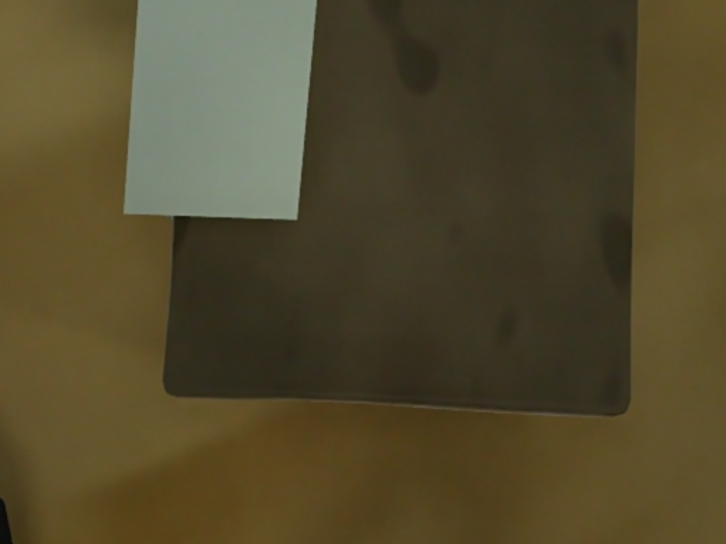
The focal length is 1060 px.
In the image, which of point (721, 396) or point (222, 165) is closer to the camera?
point (222, 165)

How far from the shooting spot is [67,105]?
0.779 feet

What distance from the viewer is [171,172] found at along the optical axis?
0.158 m

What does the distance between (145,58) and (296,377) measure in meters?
0.053

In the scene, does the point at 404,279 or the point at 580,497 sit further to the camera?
the point at 580,497

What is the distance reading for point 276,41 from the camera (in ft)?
0.524

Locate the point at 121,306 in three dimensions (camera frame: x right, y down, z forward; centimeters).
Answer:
(-5.3, 0.8, 23.5)

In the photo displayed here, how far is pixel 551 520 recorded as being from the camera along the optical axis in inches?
9.11

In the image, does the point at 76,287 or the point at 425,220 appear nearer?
the point at 425,220

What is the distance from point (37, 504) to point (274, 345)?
0.333ft

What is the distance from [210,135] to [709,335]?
0.425ft

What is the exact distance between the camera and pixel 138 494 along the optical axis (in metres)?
0.232

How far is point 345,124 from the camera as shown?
161mm

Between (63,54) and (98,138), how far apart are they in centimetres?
2.1

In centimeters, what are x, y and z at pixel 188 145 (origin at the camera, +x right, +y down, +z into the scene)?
(-2.6, -1.9, 15.8)

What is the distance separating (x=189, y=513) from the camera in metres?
0.232

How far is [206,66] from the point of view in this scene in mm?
159

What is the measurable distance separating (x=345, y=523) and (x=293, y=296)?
0.089 metres

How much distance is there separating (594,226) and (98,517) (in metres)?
0.132

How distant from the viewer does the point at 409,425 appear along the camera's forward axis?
0.763 feet

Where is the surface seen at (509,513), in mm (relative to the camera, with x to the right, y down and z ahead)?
(32, 53, 231)
